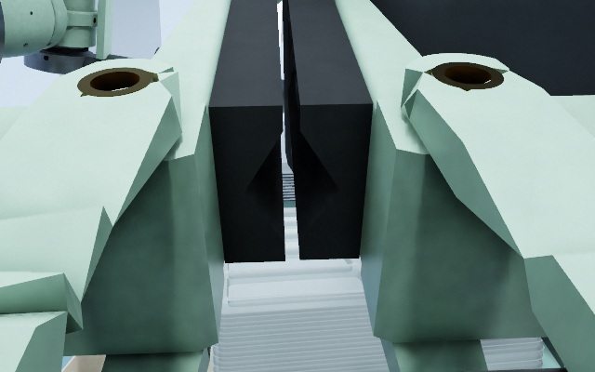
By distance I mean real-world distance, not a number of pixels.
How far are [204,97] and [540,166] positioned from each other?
33 mm

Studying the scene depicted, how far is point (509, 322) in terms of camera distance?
0.182 feet

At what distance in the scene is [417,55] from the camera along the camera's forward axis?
0.063 meters

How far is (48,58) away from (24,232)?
708 millimetres

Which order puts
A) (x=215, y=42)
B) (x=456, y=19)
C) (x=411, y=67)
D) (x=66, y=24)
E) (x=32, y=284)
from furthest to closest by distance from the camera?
(x=66, y=24), (x=456, y=19), (x=215, y=42), (x=411, y=67), (x=32, y=284)

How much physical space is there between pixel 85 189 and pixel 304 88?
3.0cm

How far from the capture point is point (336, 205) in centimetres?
6.1

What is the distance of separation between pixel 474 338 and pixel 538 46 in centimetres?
7.2

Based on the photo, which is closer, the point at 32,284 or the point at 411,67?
the point at 32,284

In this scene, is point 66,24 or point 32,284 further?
point 66,24

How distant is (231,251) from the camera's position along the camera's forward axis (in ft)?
0.209

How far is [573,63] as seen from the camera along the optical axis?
0.353 feet

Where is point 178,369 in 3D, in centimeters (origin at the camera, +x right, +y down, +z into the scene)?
(-1.2, 1.9, 5.4)

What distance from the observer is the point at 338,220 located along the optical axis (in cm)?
6.2

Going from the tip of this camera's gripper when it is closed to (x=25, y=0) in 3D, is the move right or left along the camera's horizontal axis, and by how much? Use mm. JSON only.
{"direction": "left", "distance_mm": 282}

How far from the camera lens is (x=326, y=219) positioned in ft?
0.203

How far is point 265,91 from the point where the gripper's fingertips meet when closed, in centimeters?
4.5

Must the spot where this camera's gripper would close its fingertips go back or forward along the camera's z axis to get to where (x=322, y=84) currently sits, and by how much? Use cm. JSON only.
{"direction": "back", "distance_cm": 4.0}

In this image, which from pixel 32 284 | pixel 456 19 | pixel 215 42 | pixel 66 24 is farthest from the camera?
pixel 66 24

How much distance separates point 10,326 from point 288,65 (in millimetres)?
82

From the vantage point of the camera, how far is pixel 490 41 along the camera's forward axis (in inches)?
4.10

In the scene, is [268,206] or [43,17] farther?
[43,17]

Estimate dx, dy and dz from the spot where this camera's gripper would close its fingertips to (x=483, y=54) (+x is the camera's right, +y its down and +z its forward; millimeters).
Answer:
(40, 0, 8)

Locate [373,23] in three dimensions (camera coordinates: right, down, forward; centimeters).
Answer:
(1.0, -2.2, 7.2)

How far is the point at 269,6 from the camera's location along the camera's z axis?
0.269 feet

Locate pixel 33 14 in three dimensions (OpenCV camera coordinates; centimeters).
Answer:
(-28.2, -18.3, 55.8)

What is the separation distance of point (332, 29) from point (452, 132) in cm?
4.1
